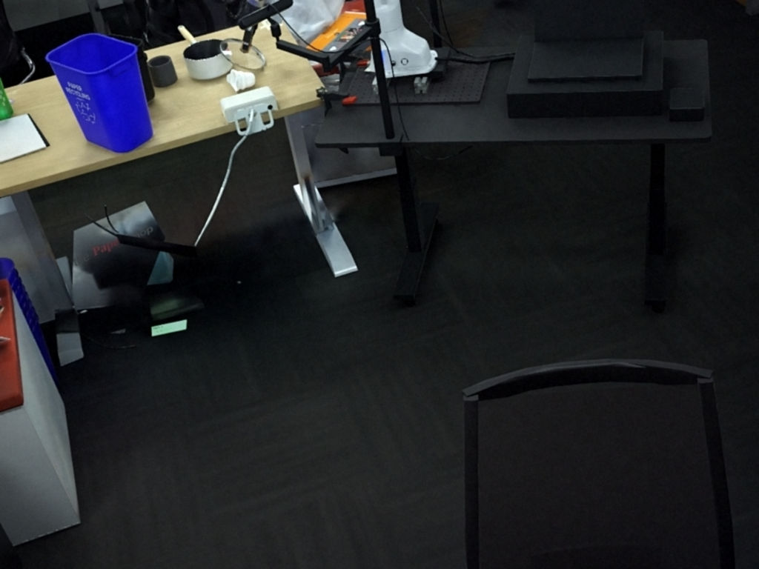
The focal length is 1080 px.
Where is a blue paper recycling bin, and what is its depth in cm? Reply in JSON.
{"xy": [98, 98], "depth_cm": 332.5}
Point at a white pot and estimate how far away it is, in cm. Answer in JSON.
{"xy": [213, 64], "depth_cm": 375.9}
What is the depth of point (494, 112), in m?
3.39
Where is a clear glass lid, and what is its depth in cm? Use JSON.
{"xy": [243, 58], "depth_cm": 375.8}
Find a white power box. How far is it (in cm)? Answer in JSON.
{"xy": [244, 101], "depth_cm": 350.8}
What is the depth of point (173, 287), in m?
4.13
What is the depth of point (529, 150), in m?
4.52
